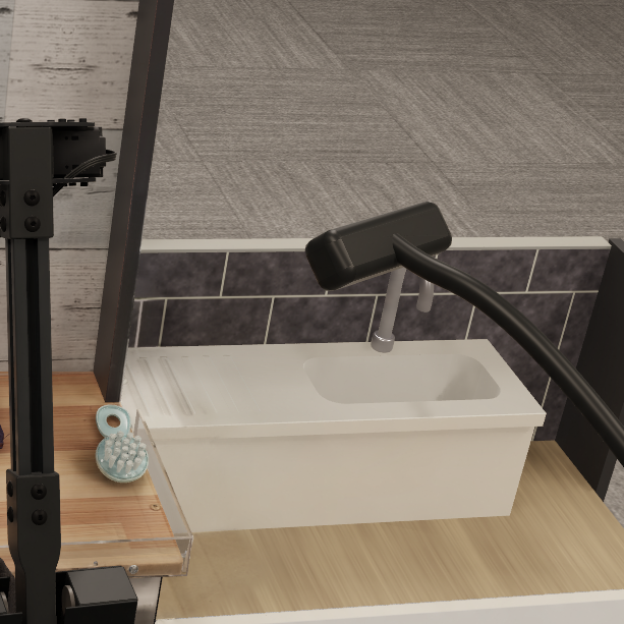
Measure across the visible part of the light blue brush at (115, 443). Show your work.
Real size: about 3.8 cm
Edge pixels: (98, 443), (146, 443)
Apparent size = 146 - 98 = 48 px
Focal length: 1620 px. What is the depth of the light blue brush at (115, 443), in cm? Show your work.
Distance = focal length * real size / apparent size = 1620 * 3.8 / 48 = 128.2 cm
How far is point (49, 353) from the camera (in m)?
0.877
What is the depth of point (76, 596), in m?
0.886
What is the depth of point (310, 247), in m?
0.800
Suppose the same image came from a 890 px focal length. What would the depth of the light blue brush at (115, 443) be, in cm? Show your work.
Distance = focal length * real size / apparent size = 890 * 3.8 / 48 = 70.5 cm
